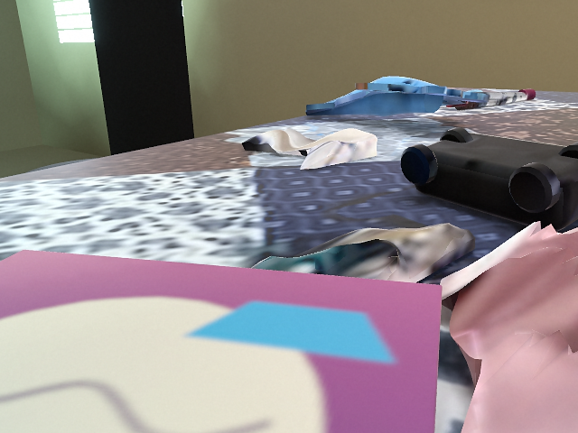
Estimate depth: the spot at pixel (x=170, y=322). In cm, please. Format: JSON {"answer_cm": 12.7}
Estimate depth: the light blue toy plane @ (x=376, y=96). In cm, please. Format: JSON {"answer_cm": 52.4}
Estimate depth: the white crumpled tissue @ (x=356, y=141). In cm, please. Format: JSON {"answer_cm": 38.9}
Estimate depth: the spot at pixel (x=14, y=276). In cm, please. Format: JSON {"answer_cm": 15.8}
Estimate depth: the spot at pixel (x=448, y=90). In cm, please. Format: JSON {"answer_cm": 47.2}
